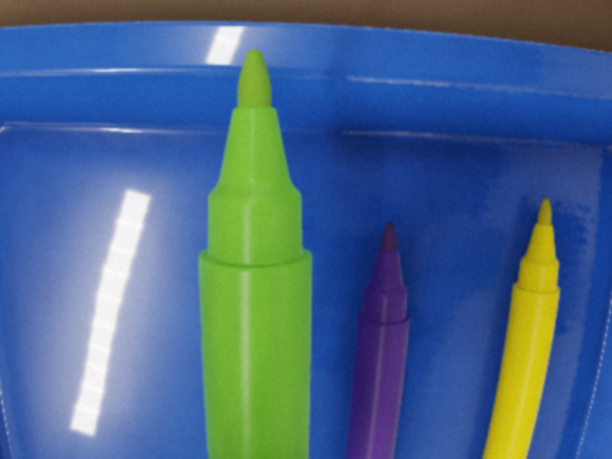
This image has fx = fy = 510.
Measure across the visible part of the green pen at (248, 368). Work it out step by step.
Actual span ≈ 1.5 cm
Edge pixels: (202, 368), (310, 368)
Apparent span = 310 - 202 = 108 px
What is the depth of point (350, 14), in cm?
14.7
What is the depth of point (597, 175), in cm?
14.7
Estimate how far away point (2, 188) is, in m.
0.146
